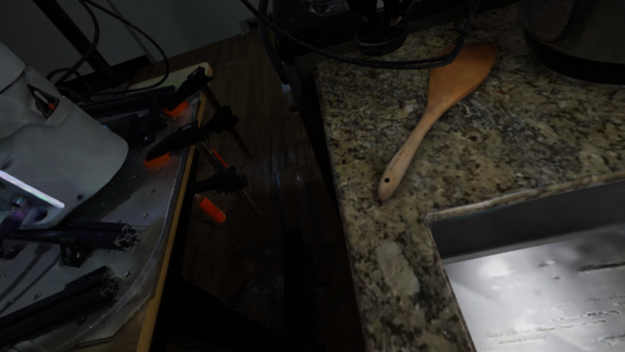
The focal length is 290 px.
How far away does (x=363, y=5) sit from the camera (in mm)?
446

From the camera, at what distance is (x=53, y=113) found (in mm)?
346

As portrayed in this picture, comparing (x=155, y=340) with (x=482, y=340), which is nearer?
(x=155, y=340)

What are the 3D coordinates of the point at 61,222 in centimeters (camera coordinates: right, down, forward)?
(-32.6, 6.0, 38.2)

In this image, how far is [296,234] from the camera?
125.3 cm

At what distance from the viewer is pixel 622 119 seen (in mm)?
350

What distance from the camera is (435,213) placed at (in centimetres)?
33.9

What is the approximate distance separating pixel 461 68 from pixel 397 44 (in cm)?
10.9

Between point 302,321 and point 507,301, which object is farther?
point 302,321

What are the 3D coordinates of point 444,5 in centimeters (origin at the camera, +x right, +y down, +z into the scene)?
(24.6, -31.8, 54.7)

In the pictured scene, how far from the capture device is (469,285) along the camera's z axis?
1.369 ft

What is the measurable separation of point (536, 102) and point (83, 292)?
596 mm

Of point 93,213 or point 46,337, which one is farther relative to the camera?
point 93,213

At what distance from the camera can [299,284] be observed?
111.5 cm

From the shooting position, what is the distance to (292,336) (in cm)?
100.8

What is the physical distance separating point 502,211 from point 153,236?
425 millimetres

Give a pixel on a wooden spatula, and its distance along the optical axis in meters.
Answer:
[446,90], 0.443 meters

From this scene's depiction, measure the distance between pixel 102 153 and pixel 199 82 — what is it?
216 millimetres
